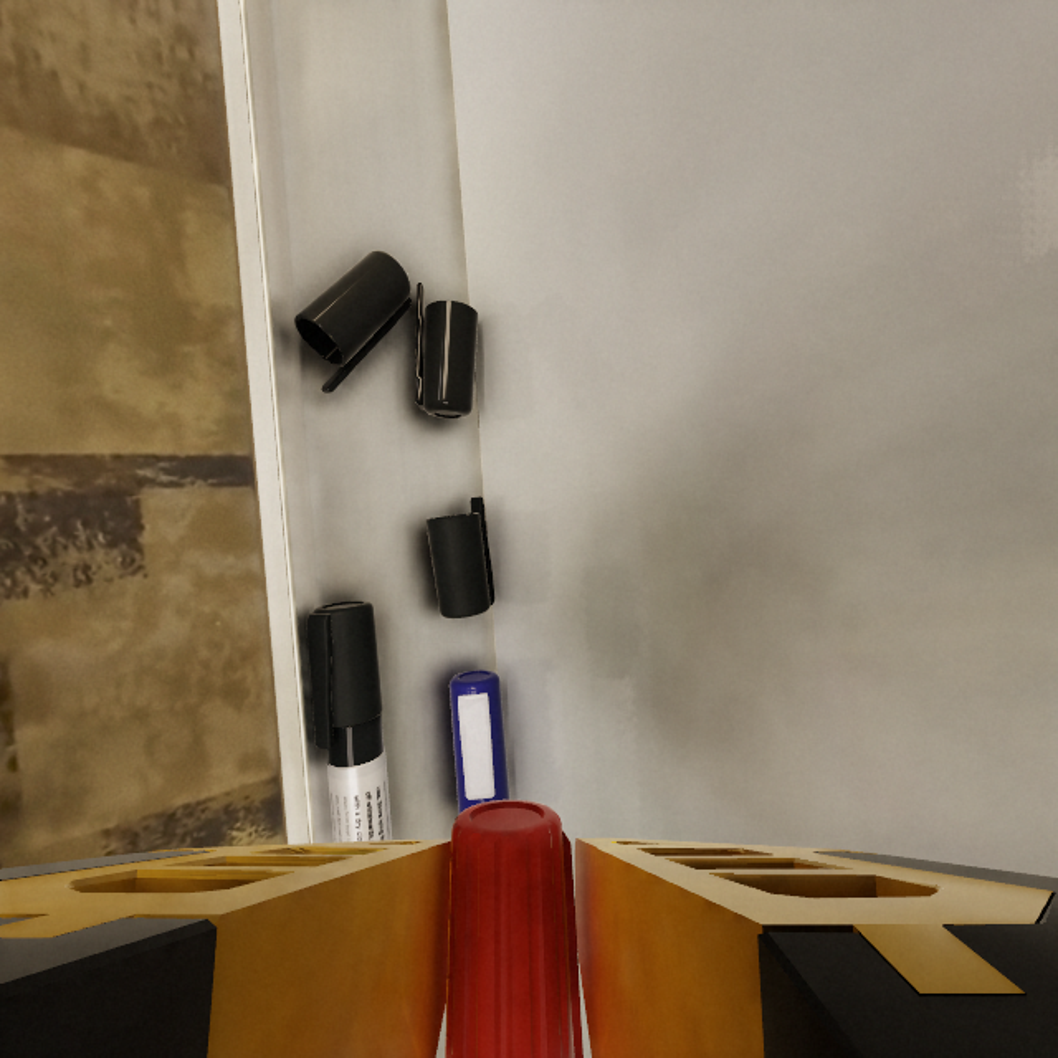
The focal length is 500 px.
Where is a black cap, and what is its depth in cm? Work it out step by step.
Pixel: (352, 668)
Edge pixels: (339, 601), (348, 725)
Size in pixels = √((348 − 339)² + (725 − 601)²) = 124 px
Real size ≈ 3.3 cm
Depth = focal length × real size ÷ size in pixels = 500 × 3.3 ÷ 124 = 13.3 cm
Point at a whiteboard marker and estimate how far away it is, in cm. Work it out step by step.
Pixel: (371, 799)
Edge pixels: (329, 780), (386, 776)
Size in pixels = √((386 − 329)² + (780 − 776)²) = 57 px
Real size ≈ 1.4 cm
Depth = focal length × real size ÷ size in pixels = 500 × 1.4 ÷ 57 = 12.3 cm
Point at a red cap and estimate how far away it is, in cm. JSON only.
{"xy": [493, 943], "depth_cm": 5.8}
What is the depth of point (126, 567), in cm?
76.1
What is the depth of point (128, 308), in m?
0.77
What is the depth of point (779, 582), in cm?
8.3
